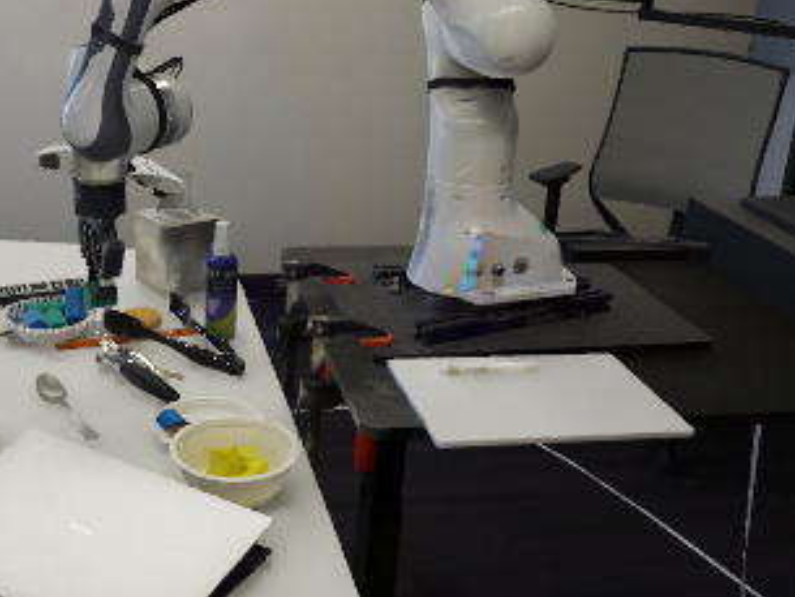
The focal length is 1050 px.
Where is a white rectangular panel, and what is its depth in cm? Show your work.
Pixel: (512, 407)
Edges: (409, 403), (659, 396)
Apparent size = √((659 - 409)² + (403 - 396)²) = 250 px
Physical size ≈ 29.5 cm
Depth = focal length · physical size / apparent size = 1050 · 29.5 / 250 = 123.9 cm
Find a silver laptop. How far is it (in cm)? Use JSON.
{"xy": [155, 540], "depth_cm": 109.4}
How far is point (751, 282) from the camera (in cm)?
158.8
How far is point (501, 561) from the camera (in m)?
2.417
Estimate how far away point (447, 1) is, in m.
1.208
